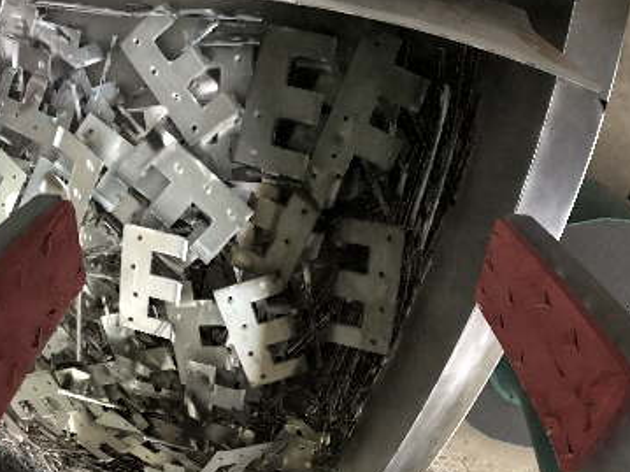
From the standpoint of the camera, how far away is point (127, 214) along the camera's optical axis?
1.107 ft

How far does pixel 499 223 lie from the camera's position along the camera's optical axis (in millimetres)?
72

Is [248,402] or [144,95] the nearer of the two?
[144,95]

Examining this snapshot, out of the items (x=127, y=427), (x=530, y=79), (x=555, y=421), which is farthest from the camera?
(x=127, y=427)

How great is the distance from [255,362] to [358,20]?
271 millimetres

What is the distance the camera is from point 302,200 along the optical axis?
322 millimetres

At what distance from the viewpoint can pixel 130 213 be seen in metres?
0.34

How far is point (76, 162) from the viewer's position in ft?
0.97

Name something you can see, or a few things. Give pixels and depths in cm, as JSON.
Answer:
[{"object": "grey metal bracket", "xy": [171, 288], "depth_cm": 33.9}]

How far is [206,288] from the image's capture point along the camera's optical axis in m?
0.39

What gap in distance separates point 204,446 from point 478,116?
0.36m

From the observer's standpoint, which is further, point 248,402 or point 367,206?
point 248,402

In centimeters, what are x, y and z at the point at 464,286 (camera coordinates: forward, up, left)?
(24.8, -2.9, -8.5)

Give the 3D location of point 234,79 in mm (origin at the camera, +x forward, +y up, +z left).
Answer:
(304, 111, 56)

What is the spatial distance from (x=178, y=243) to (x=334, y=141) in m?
0.13

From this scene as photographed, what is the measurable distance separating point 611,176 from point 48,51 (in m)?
0.96

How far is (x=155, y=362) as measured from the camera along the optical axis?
1.208 ft

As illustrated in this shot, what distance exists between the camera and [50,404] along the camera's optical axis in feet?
1.27
